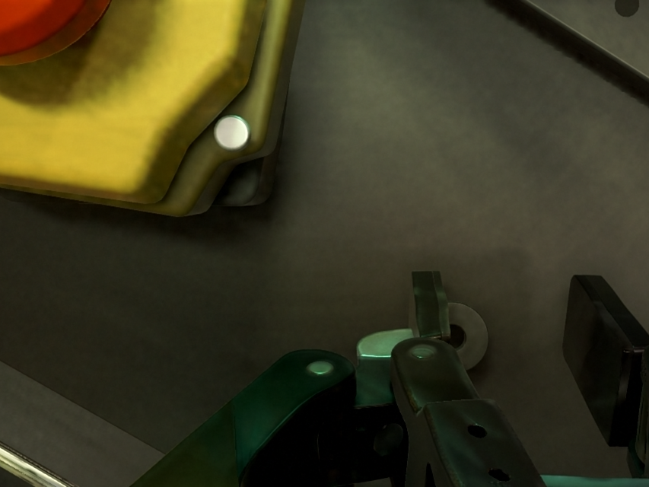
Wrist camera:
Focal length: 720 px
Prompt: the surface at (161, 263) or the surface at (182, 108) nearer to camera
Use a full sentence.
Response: Between the surface at (161, 263) and the surface at (182, 108), the one more in the foreground is the surface at (182, 108).

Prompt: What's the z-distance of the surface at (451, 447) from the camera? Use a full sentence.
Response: The picture puts the surface at (451, 447) at a depth of 9.5 cm.

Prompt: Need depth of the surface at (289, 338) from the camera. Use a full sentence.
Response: From where the picture was taken, the surface at (289, 338) is about 19.5 cm away.

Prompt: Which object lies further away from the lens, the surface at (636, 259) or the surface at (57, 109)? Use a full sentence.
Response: Comparing the surface at (57, 109) and the surface at (636, 259), the more distant object is the surface at (636, 259).

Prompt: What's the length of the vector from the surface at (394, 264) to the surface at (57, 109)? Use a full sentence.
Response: In the real scene, the surface at (394, 264) and the surface at (57, 109) are separated by 9.5 cm, point to point.

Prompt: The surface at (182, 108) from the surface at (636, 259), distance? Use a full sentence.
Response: The straight-line distance between the surface at (182, 108) and the surface at (636, 259) is 12.6 cm.

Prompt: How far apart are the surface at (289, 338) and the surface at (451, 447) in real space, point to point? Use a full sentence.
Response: A string stretched from the surface at (289, 338) to the surface at (451, 447) would measure 10.3 cm.

